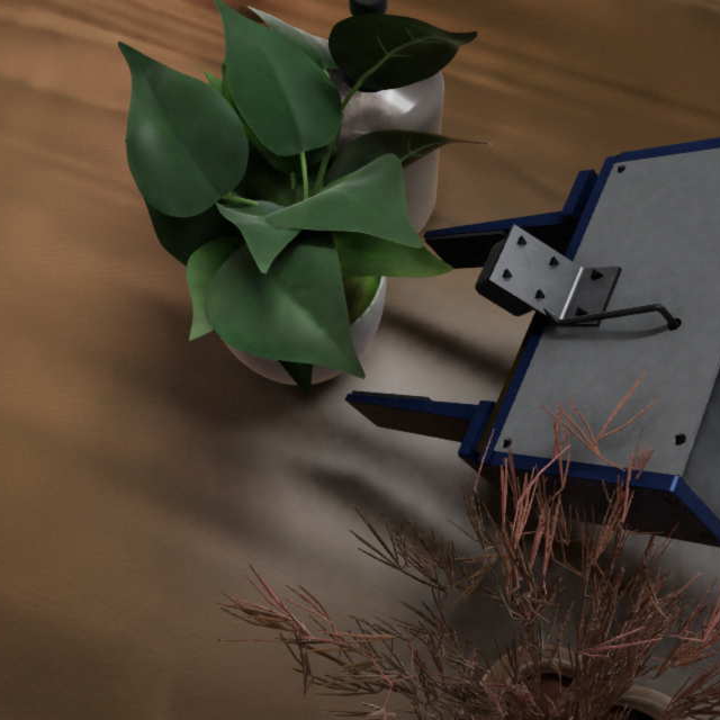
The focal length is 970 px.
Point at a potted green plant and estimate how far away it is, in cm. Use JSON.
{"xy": [300, 226], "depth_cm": 38.9}
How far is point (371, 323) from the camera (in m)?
0.488
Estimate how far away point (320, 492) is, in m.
0.528
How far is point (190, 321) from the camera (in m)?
0.577
